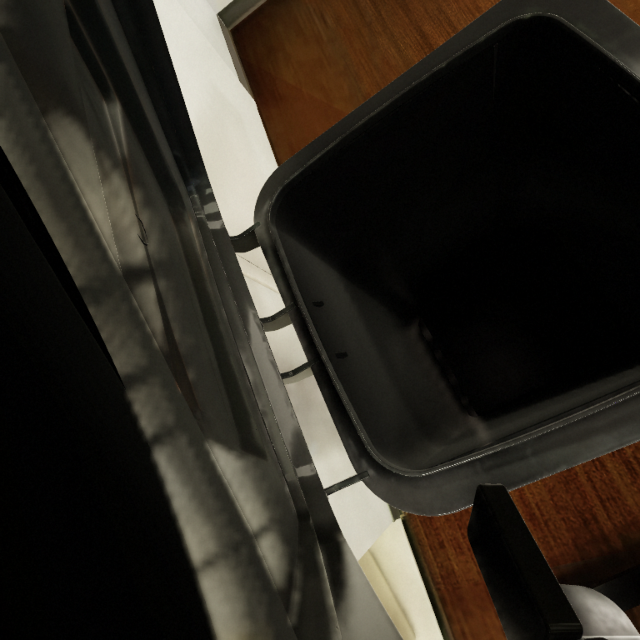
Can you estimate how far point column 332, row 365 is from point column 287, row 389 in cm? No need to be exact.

53

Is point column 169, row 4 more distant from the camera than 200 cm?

nope

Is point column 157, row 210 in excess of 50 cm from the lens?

nope

